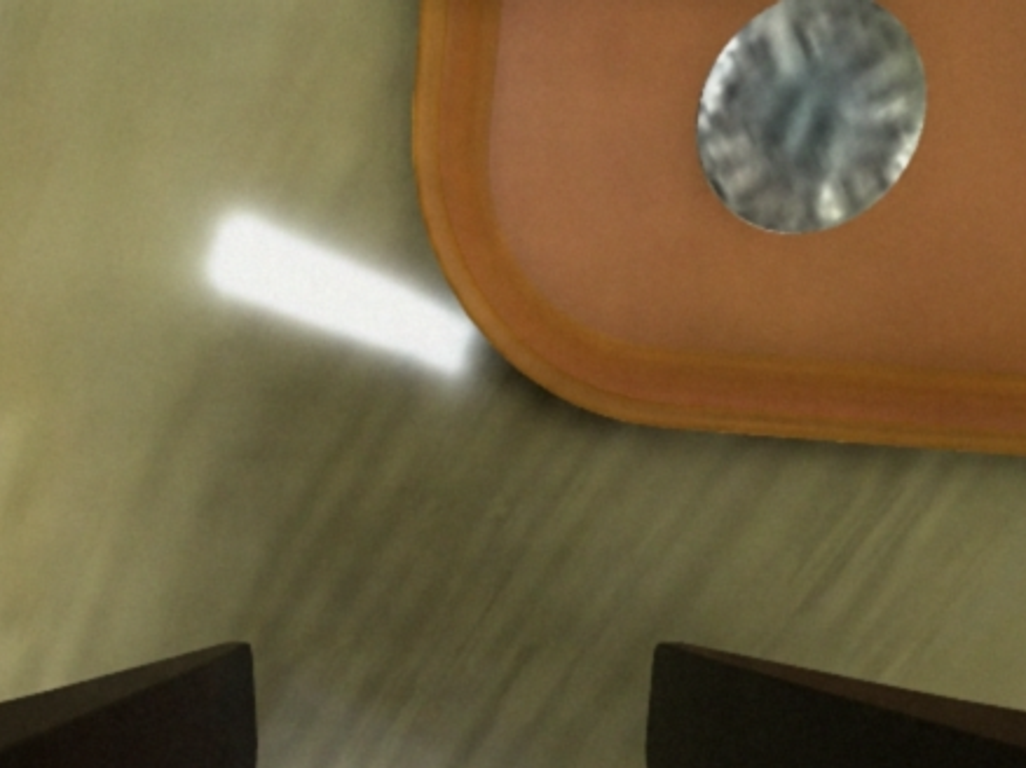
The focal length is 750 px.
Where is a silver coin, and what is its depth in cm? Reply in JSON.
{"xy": [816, 111], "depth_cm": 8.5}
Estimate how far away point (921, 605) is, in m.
0.104
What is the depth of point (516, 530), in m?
0.102
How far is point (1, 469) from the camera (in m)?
0.101
